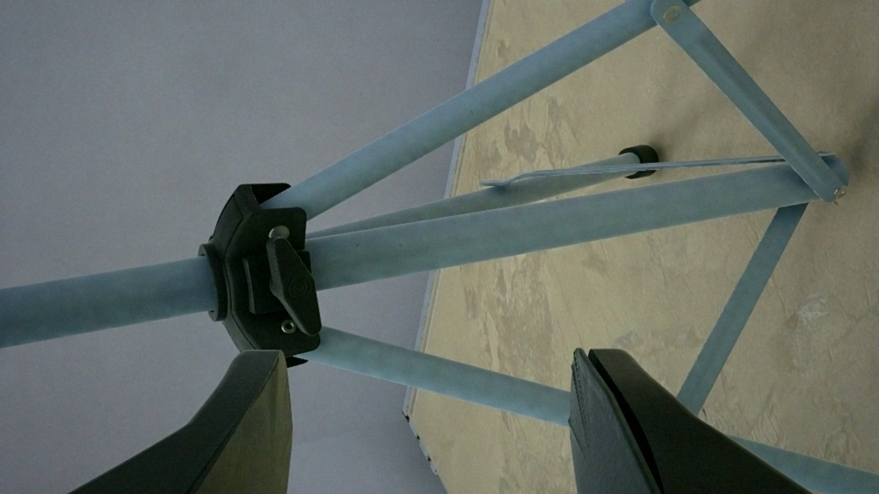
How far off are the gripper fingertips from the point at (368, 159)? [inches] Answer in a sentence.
From the fingertips, the distance to the point at (368, 159) comes to 8.7 inches.
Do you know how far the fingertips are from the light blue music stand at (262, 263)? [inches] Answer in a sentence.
The Euclidean distance from the gripper fingertips to the light blue music stand is 8.4 inches.
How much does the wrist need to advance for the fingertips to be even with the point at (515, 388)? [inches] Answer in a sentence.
Along the gripper's pointing direction, the point at (515, 388) lies ahead of the fingertips by 8.8 inches.
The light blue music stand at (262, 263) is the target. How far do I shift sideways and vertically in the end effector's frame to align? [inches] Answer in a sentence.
The alignment correction needed for the light blue music stand at (262, 263) in the gripper frame is 2.2 inches left and 0.9 inches down.
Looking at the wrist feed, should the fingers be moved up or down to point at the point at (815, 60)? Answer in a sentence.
Judging by the wrist camera, the tool tip reaches alignment with the point at (815, 60) by moving up.
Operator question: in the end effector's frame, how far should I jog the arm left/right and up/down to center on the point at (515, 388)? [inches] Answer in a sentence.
In the gripper frame, pointing the fingers straight at the point at (515, 388) calls for a shift of 1.1 inches right and 2.9 inches down.
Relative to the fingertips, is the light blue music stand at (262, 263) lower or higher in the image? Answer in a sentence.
In the image, the light blue music stand at (262, 263) appears higher than the fingertips.
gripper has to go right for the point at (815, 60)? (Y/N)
Y
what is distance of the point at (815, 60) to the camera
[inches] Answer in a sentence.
The camera is separated from the point at (815, 60) by 19.3 inches.
